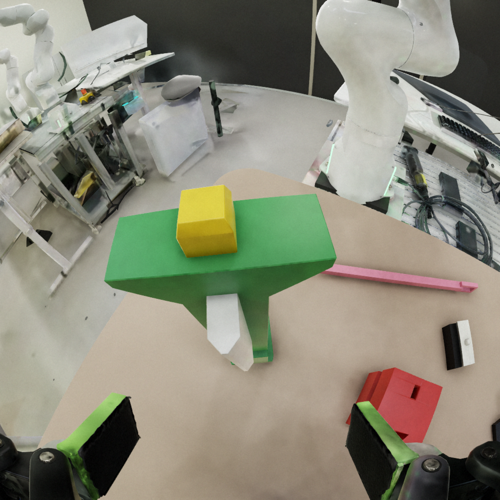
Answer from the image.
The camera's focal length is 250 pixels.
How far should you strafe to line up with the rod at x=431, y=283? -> 22.0 cm right
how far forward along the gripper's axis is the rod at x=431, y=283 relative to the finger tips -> Roughly 14.4 cm
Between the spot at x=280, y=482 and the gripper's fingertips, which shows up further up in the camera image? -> The gripper's fingertips
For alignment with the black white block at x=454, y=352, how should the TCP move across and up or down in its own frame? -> 22.7 cm right, then 2.9 cm down
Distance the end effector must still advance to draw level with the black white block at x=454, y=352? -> Roughly 10.1 cm
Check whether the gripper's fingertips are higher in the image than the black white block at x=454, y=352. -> No
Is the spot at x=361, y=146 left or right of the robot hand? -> Right
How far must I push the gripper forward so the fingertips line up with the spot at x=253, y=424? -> Roughly 11.0 cm
